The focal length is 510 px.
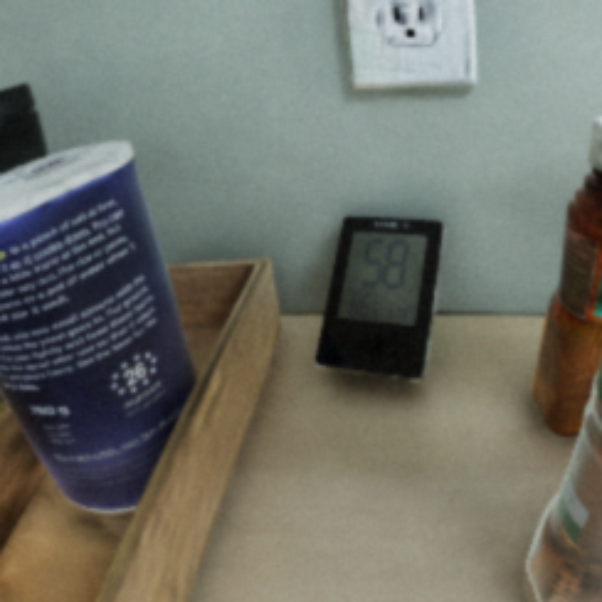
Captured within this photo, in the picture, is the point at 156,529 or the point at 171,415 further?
the point at 171,415

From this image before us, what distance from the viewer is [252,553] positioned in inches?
7.46

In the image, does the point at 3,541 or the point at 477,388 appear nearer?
the point at 3,541

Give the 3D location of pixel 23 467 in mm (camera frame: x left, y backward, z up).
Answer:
(134, -211, -77)

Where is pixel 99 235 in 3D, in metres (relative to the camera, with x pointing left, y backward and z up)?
(0.066, -0.159, 0.023)

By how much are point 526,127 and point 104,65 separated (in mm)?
253

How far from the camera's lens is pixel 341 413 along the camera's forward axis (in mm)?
256

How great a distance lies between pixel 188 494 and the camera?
180 mm

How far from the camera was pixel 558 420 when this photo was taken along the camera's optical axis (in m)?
0.215

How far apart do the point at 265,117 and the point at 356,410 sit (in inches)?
6.82

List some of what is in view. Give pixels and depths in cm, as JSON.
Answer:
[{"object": "dark blue salt canister", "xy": [62, 312], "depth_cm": 15.5}]

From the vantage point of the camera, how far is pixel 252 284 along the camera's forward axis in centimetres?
27.8

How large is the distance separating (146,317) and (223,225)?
6.15 inches

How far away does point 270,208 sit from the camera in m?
0.314

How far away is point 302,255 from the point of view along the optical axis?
32.6cm

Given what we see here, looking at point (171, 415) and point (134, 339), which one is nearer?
point (134, 339)

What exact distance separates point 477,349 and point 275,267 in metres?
0.138

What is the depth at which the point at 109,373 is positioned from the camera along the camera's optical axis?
17.2 centimetres
